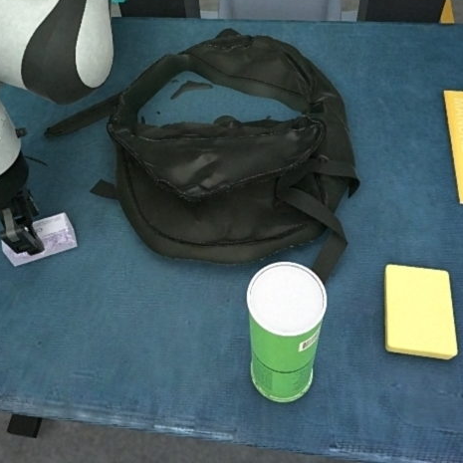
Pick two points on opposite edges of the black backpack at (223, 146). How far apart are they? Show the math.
Physical span ≈ 46.7 cm
Endpoints: (63, 118), (355, 170)
Span in pixels = √((355 - 63)² + (170 - 118)²) = 297 px
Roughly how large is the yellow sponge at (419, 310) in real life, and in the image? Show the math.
Physical span ≈ 10.4 cm
Endpoints: (419, 267), (421, 355)
Span in pixels = √((421 - 419)² + (355 - 267)²) = 88 px
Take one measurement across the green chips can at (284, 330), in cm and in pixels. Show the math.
Physical span ≈ 6.4 cm
Endpoints: (250, 330), (319, 330)
Span in pixels = 319 - 250 = 69 px
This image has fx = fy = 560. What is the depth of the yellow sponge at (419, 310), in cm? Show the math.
Depth = focal length × physical span / span in pixels = 560 × 10.4 / 88 = 66.2 cm
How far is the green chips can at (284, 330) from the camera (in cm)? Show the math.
Depth = focal length × physical span / span in pixels = 560 × 6.4 / 69 = 51.9 cm
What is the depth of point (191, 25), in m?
1.035
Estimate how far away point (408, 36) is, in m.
0.963
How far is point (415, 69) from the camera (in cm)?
91.4
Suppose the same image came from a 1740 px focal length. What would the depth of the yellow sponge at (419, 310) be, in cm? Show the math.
Depth = focal length × physical span / span in pixels = 1740 × 10.4 / 88 = 205.6 cm
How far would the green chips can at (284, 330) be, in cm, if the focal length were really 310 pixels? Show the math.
Depth = focal length × physical span / span in pixels = 310 × 6.4 / 69 = 28.8 cm
